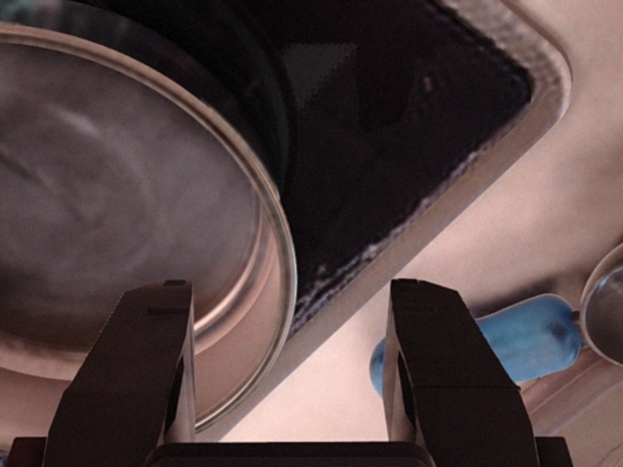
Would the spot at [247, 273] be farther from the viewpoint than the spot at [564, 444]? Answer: Yes.
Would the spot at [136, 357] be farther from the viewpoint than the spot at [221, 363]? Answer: No.
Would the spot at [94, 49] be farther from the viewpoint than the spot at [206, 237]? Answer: No.
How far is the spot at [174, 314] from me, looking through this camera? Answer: 15.3cm.
